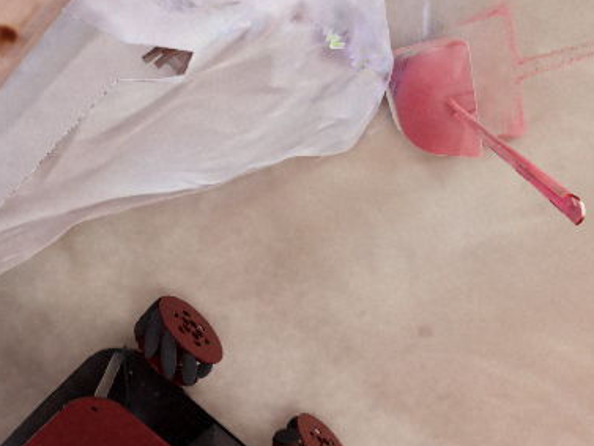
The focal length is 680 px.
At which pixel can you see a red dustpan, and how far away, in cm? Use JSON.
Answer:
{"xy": [445, 98], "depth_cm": 114.5}

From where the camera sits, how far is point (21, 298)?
1380 mm

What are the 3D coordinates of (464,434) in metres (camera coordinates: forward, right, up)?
(1.503, 0.360, -0.464)

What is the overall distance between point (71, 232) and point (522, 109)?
89.4 centimetres

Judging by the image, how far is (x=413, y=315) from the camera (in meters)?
1.414

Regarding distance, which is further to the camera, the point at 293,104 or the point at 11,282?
the point at 11,282

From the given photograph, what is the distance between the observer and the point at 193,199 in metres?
1.326

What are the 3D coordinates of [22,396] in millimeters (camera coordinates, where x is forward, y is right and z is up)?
(1451, -621, -393)

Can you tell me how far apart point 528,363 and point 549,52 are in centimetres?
62.1

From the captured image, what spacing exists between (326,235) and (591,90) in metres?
0.535

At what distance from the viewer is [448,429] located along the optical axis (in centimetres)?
149.9

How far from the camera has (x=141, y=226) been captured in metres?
1.339

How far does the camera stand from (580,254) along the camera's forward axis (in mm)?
1383

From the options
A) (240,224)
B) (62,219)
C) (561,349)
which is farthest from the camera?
(561,349)

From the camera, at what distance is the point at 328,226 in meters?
1.351

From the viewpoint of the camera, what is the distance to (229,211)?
1.336 meters

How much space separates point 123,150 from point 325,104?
0.351m

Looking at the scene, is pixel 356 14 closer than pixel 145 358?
Yes
